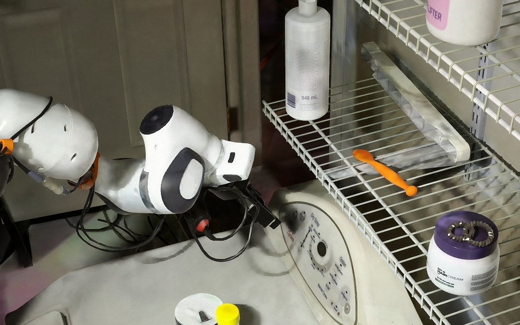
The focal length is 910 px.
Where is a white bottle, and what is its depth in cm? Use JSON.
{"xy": [306, 31], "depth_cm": 159.4}
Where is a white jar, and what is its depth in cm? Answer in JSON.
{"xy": [445, 271], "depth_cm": 129.7}
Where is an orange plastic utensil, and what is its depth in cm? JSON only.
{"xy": [393, 179], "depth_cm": 153.3}
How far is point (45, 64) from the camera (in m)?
2.839
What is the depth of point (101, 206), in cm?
344.8
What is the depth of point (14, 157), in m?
1.276
